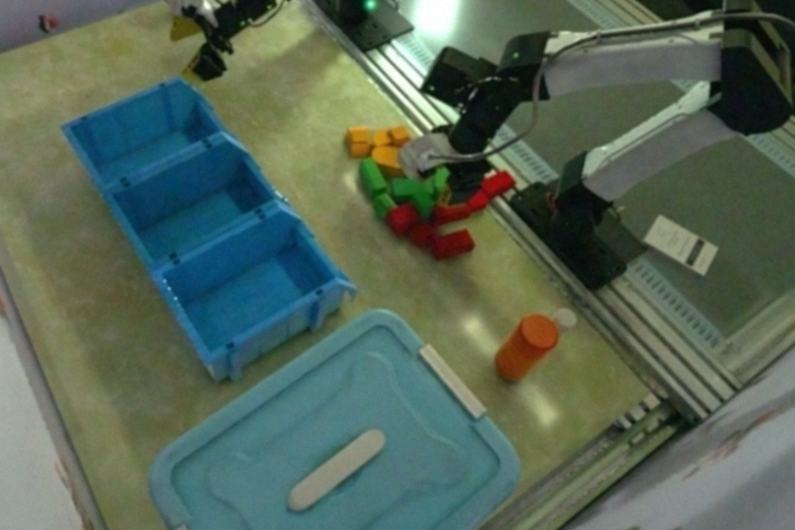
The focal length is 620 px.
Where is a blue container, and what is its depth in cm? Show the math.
Position in the image: (261, 264)
Edges: (223, 234), (288, 338)
Apparent span = √((288 − 223)² + (338 − 234)²) = 123 px
Actual span ≈ 17.4 cm
Distance from the camera = focal length × actual span ÷ apparent span = 620 × 17.4 ÷ 123 = 87.7 cm
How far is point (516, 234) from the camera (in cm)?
103.4
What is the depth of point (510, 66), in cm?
76.1
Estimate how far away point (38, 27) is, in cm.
126.8
